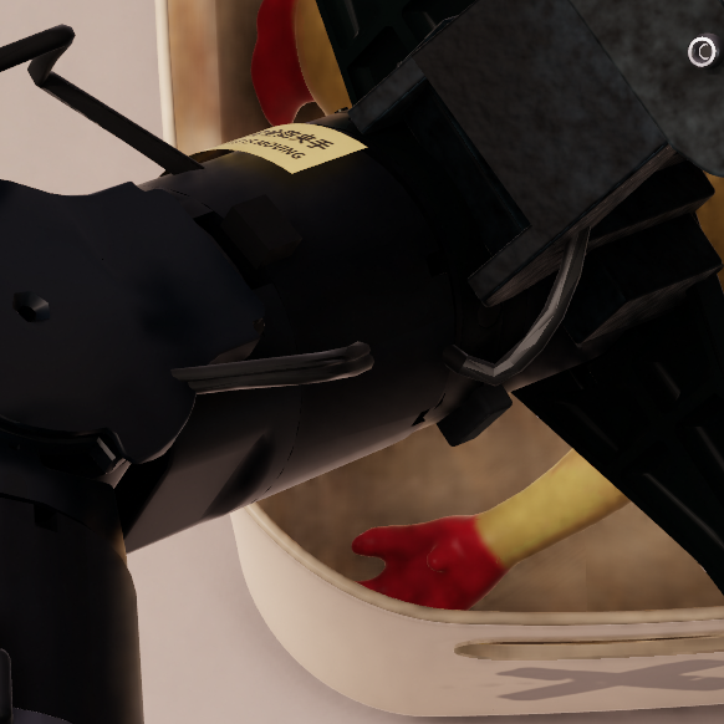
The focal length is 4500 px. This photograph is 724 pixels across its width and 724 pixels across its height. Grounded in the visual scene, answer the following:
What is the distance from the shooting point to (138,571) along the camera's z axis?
99.3 cm

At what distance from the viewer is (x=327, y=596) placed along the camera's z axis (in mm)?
865

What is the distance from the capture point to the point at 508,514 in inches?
36.86

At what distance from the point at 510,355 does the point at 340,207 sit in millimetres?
39

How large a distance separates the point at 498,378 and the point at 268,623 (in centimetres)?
22.1

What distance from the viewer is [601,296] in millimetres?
779

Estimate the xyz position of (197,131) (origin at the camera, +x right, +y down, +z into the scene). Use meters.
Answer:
(-0.034, -0.047, 0.920)

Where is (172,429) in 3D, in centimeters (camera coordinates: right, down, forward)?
(-2.9, 1.1, 69.6)

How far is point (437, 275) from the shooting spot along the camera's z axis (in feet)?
2.494

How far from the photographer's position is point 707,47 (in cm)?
73.6

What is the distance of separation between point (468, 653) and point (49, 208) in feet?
0.669

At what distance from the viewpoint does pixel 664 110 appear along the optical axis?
741mm

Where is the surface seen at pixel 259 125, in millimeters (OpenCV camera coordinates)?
(-23, -54, 1018)

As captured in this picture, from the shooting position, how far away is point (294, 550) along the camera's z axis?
0.843m

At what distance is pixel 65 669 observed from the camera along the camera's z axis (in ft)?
2.166
